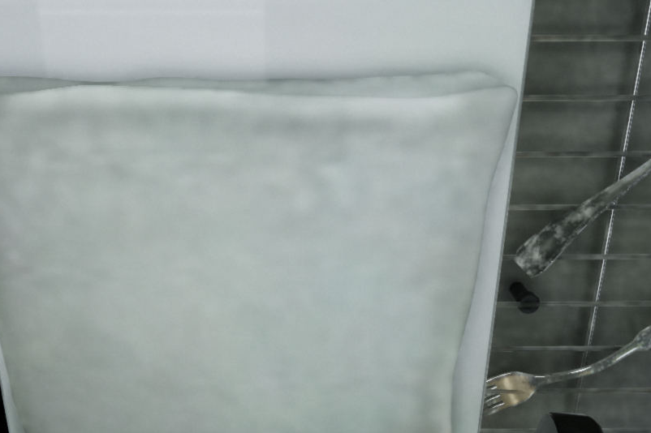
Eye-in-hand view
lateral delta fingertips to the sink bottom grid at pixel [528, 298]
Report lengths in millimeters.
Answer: right by 133
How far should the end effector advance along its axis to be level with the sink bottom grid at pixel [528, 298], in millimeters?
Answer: 167
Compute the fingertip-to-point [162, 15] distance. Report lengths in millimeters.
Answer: 59
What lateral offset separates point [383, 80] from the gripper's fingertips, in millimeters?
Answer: right by 18
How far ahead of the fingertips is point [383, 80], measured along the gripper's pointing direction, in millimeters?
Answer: 16
